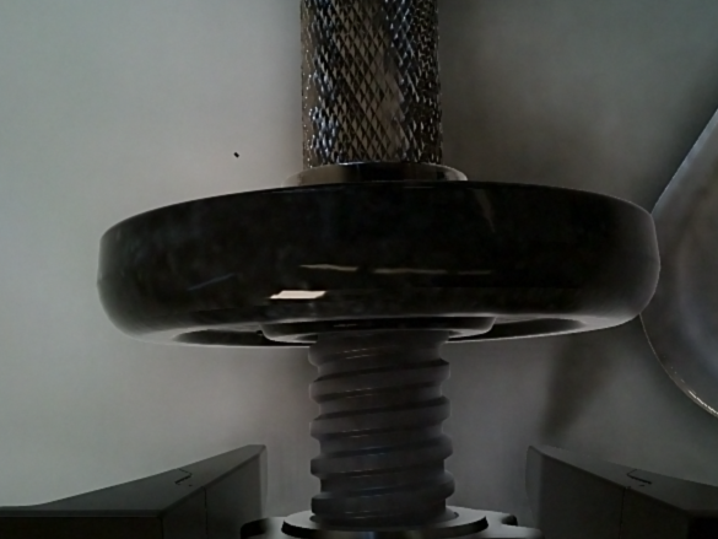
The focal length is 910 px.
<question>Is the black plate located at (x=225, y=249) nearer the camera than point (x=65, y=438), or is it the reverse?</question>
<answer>The black plate located at (x=225, y=249) is nearer.</answer>
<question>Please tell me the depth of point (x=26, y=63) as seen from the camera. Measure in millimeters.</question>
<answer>I'd estimate 215 mm.</answer>
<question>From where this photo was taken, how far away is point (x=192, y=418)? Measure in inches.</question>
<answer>8.3 in.</answer>
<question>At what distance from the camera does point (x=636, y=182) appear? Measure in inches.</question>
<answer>The camera is 7.9 in from point (x=636, y=182).</answer>
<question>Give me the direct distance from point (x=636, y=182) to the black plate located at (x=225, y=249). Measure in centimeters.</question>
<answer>I'd say 11.6 cm.</answer>
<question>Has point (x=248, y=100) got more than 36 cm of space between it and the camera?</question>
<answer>nope</answer>
